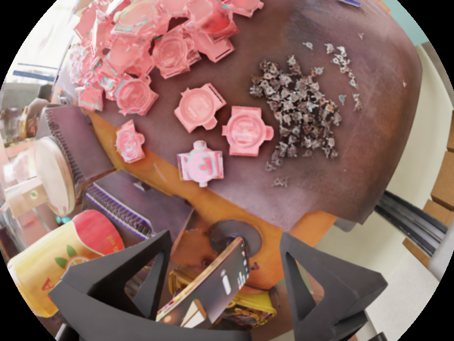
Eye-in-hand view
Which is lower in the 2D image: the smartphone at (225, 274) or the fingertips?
The smartphone at (225, 274) is lower in the 2D image.
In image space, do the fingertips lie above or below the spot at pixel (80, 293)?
The fingertips appear above the spot at pixel (80, 293) in the image.
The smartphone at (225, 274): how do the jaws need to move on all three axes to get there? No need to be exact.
0 cm to the left, 7 cm down and 2 cm forward from the fingertips.
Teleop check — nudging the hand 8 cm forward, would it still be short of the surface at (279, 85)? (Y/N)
Y
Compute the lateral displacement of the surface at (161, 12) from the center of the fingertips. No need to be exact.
Close to 7 cm to the left.
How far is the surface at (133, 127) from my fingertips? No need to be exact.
Looks like 19 cm.
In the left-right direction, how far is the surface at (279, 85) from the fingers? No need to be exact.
Maybe 6 cm to the right.
